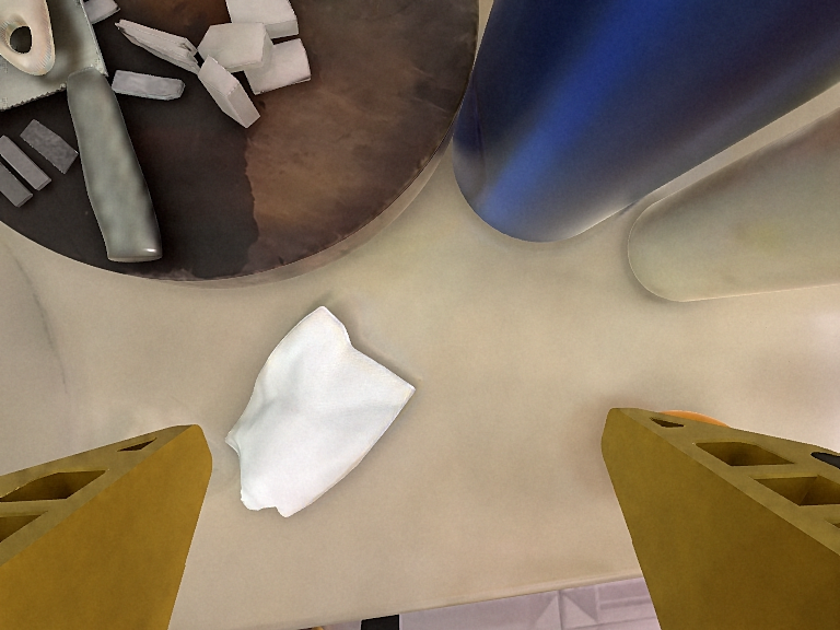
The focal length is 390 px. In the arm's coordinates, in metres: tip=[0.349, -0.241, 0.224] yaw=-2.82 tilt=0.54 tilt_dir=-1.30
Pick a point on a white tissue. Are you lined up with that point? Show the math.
White tissue: pixel (340, 401)
Where the gripper would land: (400, 371)
Offset right in the picture ~ -0.036 m
Offset up in the picture ~ -0.016 m
Picture right, in the arm's axes = (cos(yaw), sin(yaw)) = (cos(-2.82), sin(-2.82)) = (-0.949, -0.316)
Picture up, in the arm's axes = (-sin(yaw), cos(yaw)) = (0.316, -0.949)
Move = offset right * picture right + offset up * picture up = -0.036 * (-0.949, -0.316) + (-0.016) * (0.316, -0.949) = (0.029, 0.027) m
Goal = tip + move = (0.349, -0.241) + (0.029, 0.027) = (0.378, -0.214) m
Distance to move = sqrt(0.029**2 + 0.027**2) = 0.040 m
Lined up (within 0.02 m)? 0.040 >= 0.02, so no
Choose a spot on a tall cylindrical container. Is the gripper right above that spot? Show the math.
Tall cylindrical container: pixel (758, 208)
Where the gripper would land: (400, 371)
Offset right in the picture ~ 0.151 m
Offset up in the picture ~ 0.071 m
Picture right, in the arm's axes = (cos(yaw), sin(yaw)) = (cos(-2.82), sin(-2.82)) = (-0.949, -0.316)
Picture up, in the arm's axes = (-sin(yaw), cos(yaw)) = (0.316, -0.949)
Move = offset right * picture right + offset up * picture up = 0.151 * (-0.949, -0.316) + 0.071 * (0.316, -0.949) = (-0.121, -0.115) m
Goal = tip + move = (0.349, -0.241) + (-0.121, -0.115) = (0.228, -0.356) m
Distance to move = sqrt((-0.121)**2 + (-0.115)**2) = 0.167 m
Lined up (within 0.02 m)? 0.167 >= 0.02, so no
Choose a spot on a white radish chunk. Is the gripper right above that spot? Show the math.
White radish chunk: pixel (295, 66)
Where the gripper would land: (400, 371)
Offset right in the picture ~ -0.053 m
Offset up in the picture ~ 0.168 m
Picture right, in the arm's axes = (cos(yaw), sin(yaw)) = (cos(-2.82), sin(-2.82)) = (-0.949, -0.316)
Picture up, in the arm's axes = (-sin(yaw), cos(yaw)) = (0.316, -0.949)
Move = offset right * picture right + offset up * picture up = -0.053 * (-0.949, -0.316) + 0.168 * (0.316, -0.949) = (0.103, -0.143) m
Goal = tip + move = (0.349, -0.241) + (0.103, -0.143) = (0.452, -0.384) m
Distance to move = sqrt(0.103**2 + (-0.143)**2) = 0.176 m
Lined up (within 0.02 m)? 0.176 >= 0.02, so no
